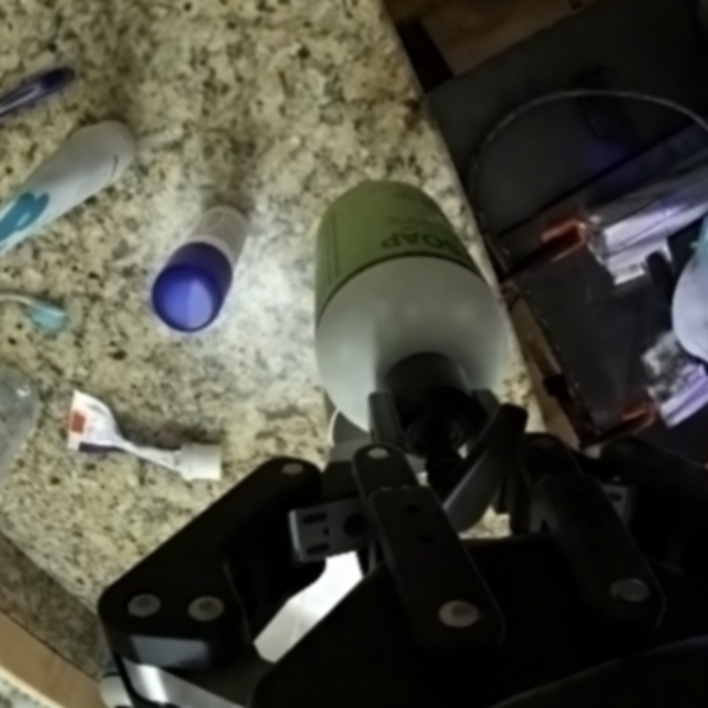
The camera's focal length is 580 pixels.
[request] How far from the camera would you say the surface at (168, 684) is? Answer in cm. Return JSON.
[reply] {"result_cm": 7.7}
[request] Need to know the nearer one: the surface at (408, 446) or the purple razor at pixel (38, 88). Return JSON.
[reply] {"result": "surface at (408, 446)"}
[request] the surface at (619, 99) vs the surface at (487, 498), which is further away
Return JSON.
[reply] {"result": "surface at (619, 99)"}
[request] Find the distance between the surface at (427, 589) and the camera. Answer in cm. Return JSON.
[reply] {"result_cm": 7.7}
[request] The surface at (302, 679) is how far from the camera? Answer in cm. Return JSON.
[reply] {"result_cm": 6.9}
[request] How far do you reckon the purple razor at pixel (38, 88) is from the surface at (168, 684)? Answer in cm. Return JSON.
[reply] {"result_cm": 35.4}
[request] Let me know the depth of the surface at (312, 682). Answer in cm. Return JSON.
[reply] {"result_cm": 6.8}
